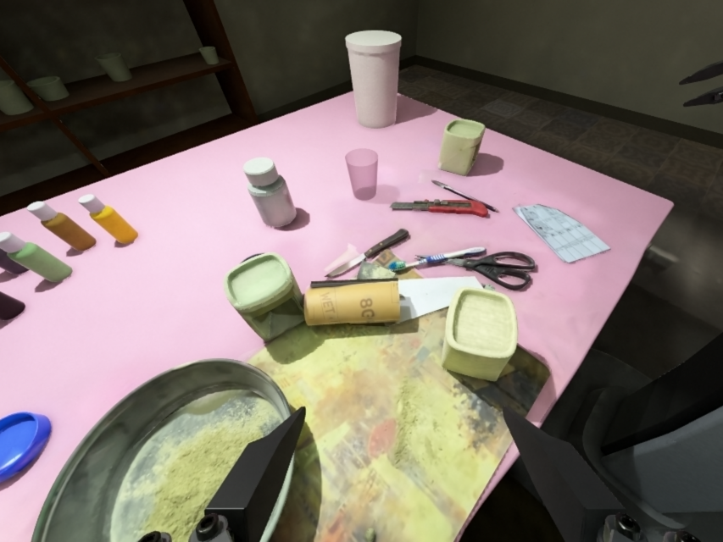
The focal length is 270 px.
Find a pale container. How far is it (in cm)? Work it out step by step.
Location: (473, 318)
Opposite edges: (471, 376), (490, 290)
Apparent size = √((490 − 471)² + (376 − 290)²) = 88 px
Real size ≈ 11.4 cm
Depth = focal length × real size ÷ apparent size = 270 × 11.4 ÷ 88 = 35.0 cm
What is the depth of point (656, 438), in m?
0.463
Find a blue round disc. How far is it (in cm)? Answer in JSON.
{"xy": [10, 457], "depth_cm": 30.8}
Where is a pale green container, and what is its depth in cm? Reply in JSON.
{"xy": [459, 135], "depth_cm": 57.8}
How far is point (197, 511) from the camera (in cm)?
27.5
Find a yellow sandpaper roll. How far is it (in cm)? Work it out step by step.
Location: (375, 306)
Opposite edges: (304, 303), (399, 297)
Apparent size = √((399 − 304)² + (303 − 297)²) = 95 px
Real size ≈ 13.0 cm
Depth = focal length × real size ÷ apparent size = 270 × 13.0 ÷ 95 = 36.9 cm
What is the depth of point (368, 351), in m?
0.385
